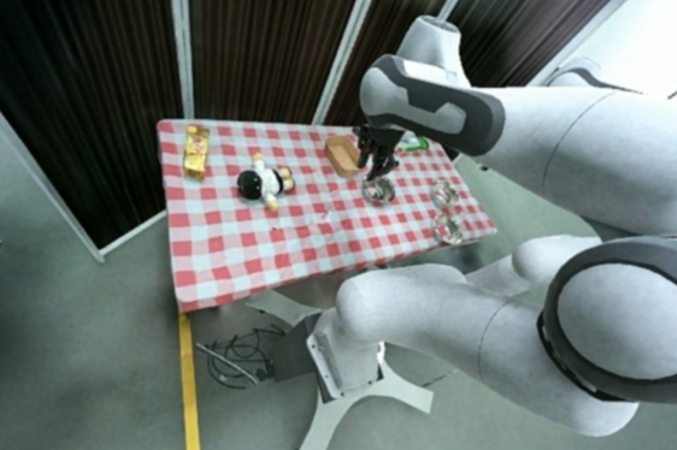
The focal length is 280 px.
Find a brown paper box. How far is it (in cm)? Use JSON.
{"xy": [345, 164], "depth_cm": 108.7}
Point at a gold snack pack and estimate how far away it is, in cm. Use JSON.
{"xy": [196, 159], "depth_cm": 80.2}
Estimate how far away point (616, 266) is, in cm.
17.5
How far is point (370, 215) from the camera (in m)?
1.026
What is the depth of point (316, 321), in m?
0.752
